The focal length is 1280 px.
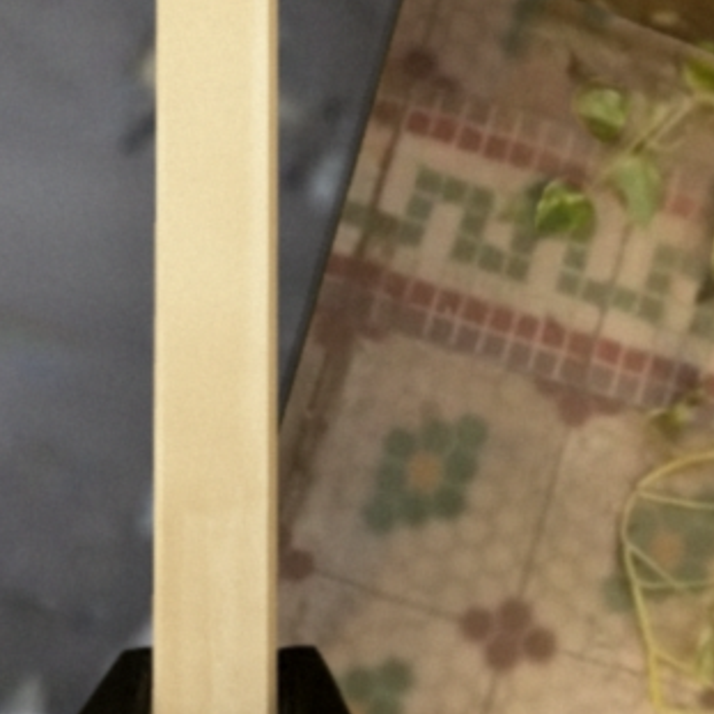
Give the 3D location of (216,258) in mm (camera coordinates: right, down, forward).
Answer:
(-12, -9, 110)

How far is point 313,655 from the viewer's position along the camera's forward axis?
116 millimetres

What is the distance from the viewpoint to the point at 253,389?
4.32 inches

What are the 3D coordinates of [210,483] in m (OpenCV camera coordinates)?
(-0.013, 0.011, 0.109)

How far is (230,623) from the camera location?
10.9 cm

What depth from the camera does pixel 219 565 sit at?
10.9 centimetres

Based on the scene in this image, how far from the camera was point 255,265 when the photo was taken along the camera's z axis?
11.0cm

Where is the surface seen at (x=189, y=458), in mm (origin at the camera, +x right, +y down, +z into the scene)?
(-14, 9, 109)

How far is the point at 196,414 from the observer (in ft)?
0.359

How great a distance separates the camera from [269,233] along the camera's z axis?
0.363ft

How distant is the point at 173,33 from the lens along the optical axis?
0.111 metres

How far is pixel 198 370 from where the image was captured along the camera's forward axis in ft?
0.359
